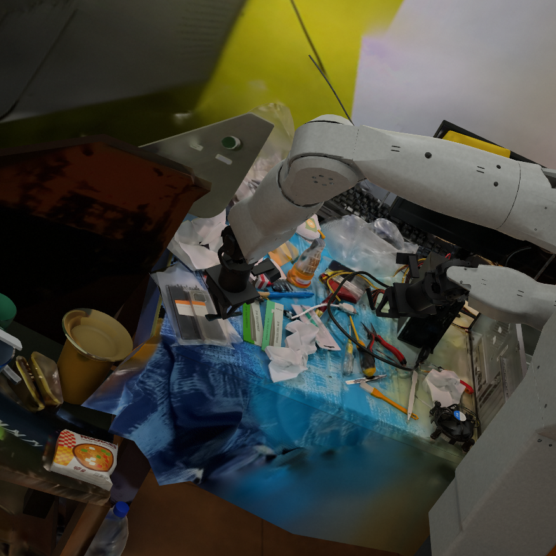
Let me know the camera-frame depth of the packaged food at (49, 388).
From where the picture was taken, the packaged food at (49, 388) is about 274 centimeters away.
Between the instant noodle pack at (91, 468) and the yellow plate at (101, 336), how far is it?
A straight line from the yellow plate at (101, 336) to the instant noodle pack at (91, 468) would be 29 centimeters long.
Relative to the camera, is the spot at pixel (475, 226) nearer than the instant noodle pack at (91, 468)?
No
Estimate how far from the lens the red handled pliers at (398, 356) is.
The photo places the red handled pliers at (398, 356) at a depth of 291 centimeters.
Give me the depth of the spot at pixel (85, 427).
In this image, the depth of the spot at pixel (85, 427) is roughly 277 centimeters.
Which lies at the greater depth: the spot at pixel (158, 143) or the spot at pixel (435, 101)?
Checking the spot at pixel (158, 143) against the spot at pixel (435, 101), the farther from the camera turns out to be the spot at pixel (435, 101).
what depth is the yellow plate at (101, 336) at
The yellow plate at (101, 336) has a depth from the camera of 279 centimeters.
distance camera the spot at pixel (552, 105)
Looking through the camera, the spot at pixel (552, 105) is about 331 centimeters away.
